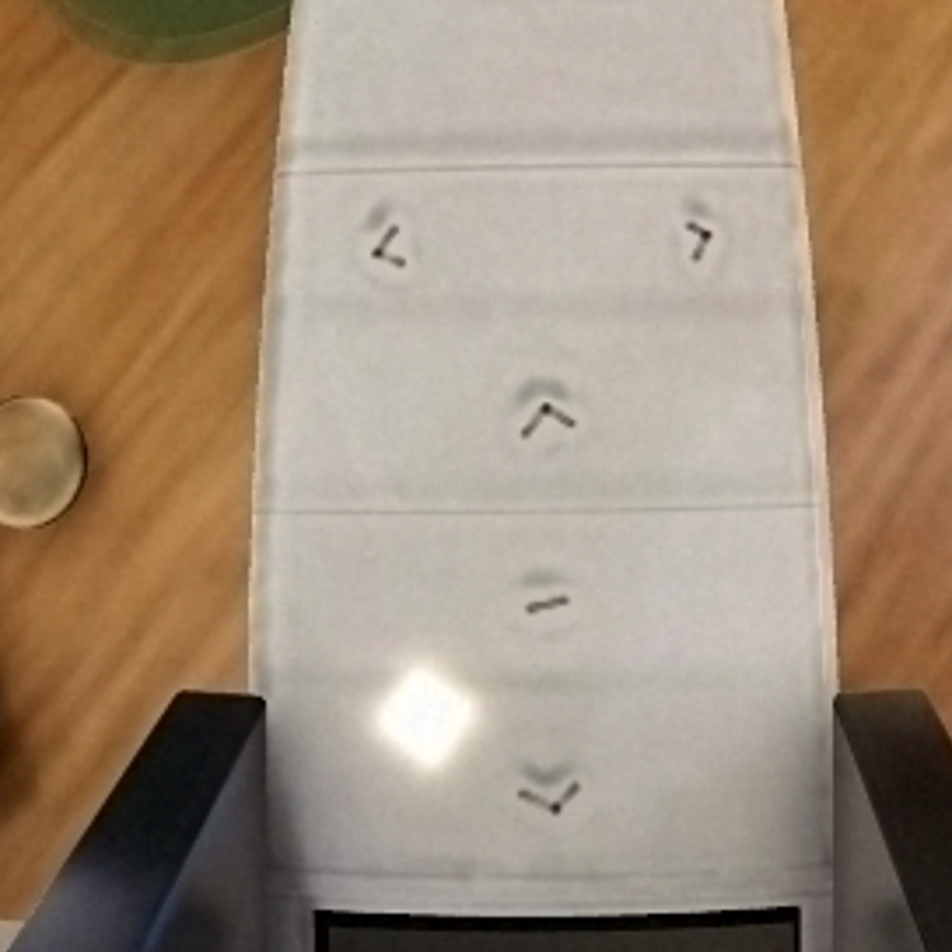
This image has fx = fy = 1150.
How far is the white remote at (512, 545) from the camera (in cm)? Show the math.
Physical span ~ 4.2 cm
Opposite edges: (252, 548), (832, 543)
Apparent span = sqrt((832 - 252)**2 + (548 - 543)**2) = 580 px
Distance from the camera = focal length * physical span / apparent span = 1150 * 4.2 / 580 = 8.3 cm
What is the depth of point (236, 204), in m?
0.170
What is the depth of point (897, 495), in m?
0.163
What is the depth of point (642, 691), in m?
0.078
